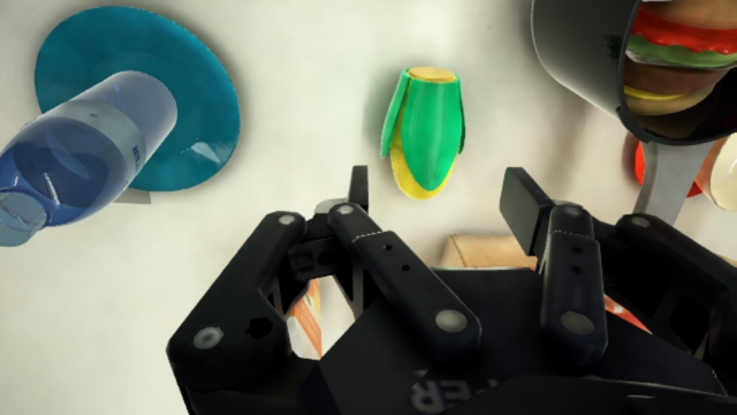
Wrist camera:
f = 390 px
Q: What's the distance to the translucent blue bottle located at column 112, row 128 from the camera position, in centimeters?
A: 14.7 cm
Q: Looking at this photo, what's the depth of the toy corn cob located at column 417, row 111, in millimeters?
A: 197 mm
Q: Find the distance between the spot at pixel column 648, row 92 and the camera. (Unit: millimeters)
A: 183 mm
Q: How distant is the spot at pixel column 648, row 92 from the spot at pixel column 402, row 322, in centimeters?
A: 17.9 cm
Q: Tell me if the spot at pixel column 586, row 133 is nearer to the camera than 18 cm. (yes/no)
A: No
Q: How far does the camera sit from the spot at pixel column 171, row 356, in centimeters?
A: 7.6 cm
